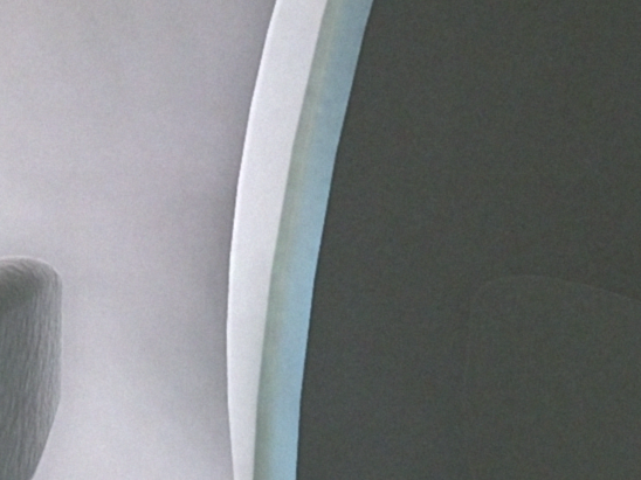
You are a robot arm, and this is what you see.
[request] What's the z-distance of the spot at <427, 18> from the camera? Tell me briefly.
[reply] About 13.6 centimeters.
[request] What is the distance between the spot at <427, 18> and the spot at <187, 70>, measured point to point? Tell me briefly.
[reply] Around 2.7 centimeters.
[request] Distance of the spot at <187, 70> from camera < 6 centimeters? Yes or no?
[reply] No.
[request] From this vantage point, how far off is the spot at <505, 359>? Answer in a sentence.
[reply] It's about 10.2 centimeters away.
